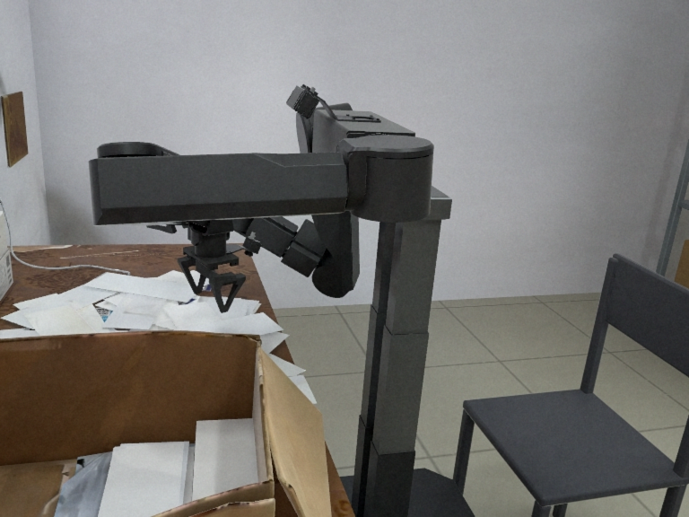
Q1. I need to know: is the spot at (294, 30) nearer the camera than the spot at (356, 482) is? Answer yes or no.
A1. no

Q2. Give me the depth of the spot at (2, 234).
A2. about 4.8 feet

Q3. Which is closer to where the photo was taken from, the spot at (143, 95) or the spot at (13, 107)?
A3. the spot at (13, 107)

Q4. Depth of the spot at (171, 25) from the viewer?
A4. about 8.9 feet

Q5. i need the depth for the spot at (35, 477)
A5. about 2.9 feet

